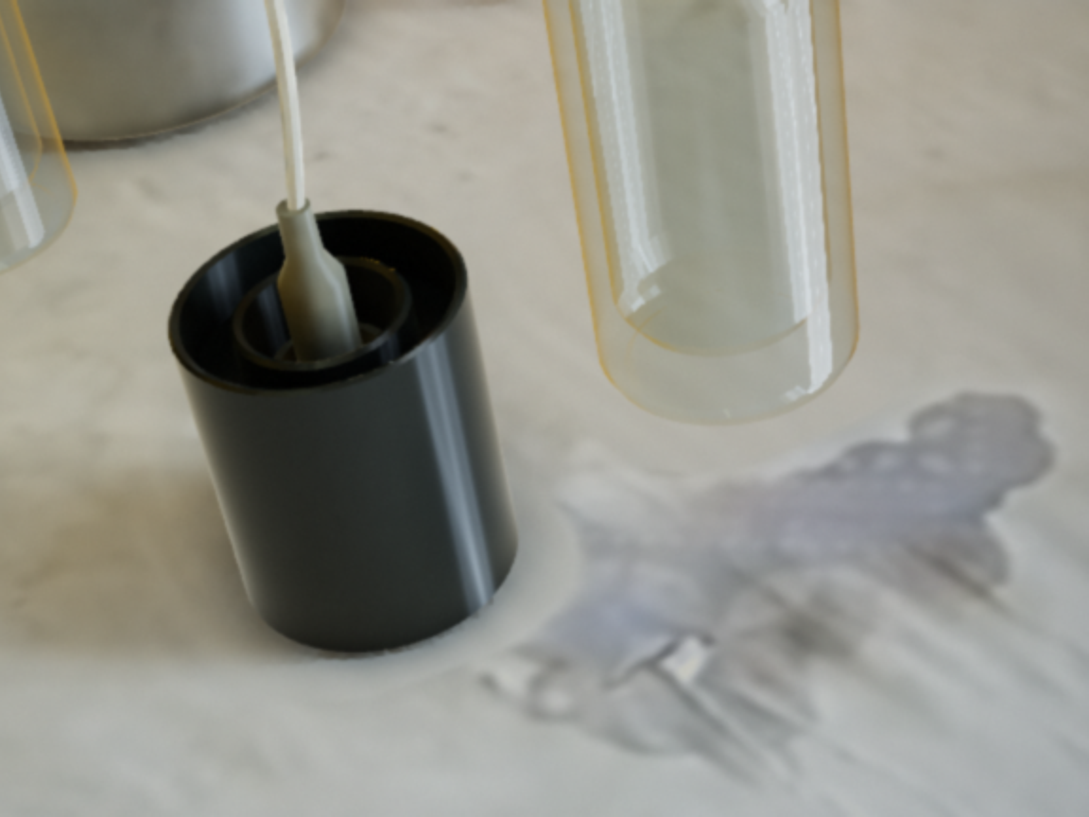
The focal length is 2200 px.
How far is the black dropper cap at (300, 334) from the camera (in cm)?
22.4
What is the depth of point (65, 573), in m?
0.261
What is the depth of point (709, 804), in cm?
21.6
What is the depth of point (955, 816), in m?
0.209
